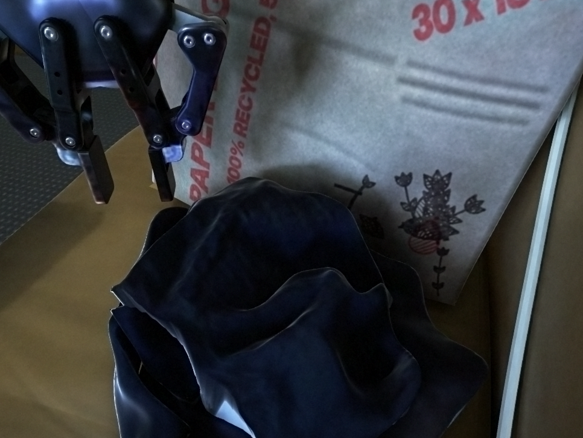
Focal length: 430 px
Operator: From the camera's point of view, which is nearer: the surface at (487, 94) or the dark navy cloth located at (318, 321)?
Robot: dark navy cloth located at (318, 321)
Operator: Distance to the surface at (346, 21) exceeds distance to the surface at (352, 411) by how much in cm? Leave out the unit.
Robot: 7.6
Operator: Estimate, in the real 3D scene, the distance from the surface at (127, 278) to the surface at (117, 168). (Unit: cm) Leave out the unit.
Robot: 33.6
